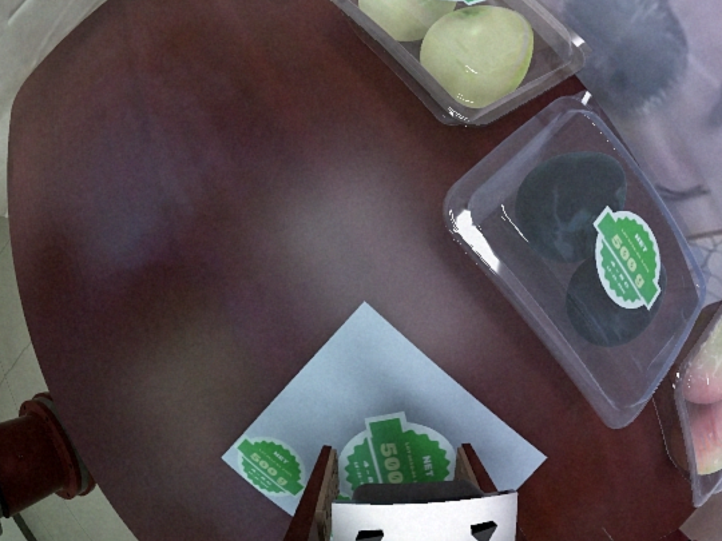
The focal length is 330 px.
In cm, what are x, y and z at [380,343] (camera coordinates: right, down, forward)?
(1.2, 4.6, 20.1)

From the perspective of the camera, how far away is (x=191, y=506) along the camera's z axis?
197mm

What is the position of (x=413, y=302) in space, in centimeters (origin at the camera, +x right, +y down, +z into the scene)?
(3.3, 2.0, 20.4)

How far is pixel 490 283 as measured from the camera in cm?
20.3

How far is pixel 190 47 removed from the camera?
23.2cm

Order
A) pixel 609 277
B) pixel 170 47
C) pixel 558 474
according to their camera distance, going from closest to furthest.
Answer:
pixel 609 277 < pixel 558 474 < pixel 170 47

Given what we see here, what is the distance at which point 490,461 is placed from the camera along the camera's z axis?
7.50 inches

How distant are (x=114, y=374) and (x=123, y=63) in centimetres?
30.9

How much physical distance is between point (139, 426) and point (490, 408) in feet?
0.886

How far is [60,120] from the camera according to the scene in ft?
0.775

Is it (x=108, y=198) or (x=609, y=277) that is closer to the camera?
(x=609, y=277)

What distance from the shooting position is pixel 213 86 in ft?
0.739

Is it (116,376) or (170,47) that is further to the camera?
(170,47)

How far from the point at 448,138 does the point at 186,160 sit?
0.648 ft

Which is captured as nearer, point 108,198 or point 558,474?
point 558,474

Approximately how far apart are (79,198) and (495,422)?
0.396 metres

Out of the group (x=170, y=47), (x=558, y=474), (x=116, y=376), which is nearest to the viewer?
(x=558, y=474)

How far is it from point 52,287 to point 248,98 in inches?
10.18

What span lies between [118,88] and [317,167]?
0.247 metres

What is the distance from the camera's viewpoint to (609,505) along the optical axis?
0.591ft

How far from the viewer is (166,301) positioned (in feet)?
0.694

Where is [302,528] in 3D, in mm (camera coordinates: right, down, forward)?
(-18, 74, 73)

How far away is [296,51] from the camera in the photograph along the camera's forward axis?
0.737 ft
